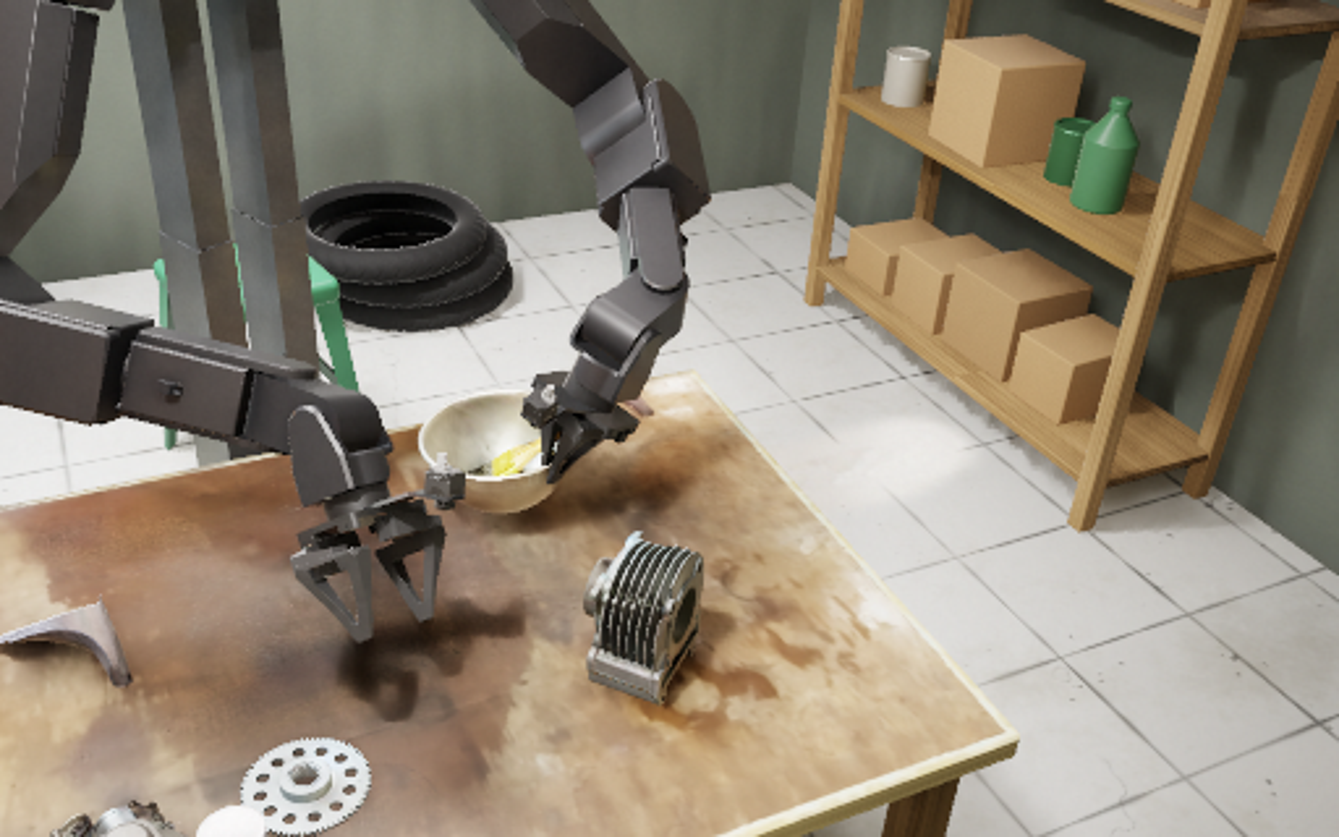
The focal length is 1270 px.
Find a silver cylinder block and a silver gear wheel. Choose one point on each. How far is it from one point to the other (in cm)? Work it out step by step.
Silver cylinder block: at (623, 600), depth: about 114.9 cm
Silver gear wheel: at (330, 785), depth: about 106.8 cm
Offset across the image: about 28.3 cm
Depth offset = 114.9 - 106.8 = 8.1 cm
Total distance = sqrt(offset across the image^2 + depth offset^2) = sqrt(28.3^2 + 8.1^2) = 29.4 cm
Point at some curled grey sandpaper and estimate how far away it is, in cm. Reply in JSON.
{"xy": [79, 626], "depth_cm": 121.7}
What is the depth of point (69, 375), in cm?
104.5
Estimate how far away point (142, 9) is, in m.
1.256
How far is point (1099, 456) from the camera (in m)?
2.499
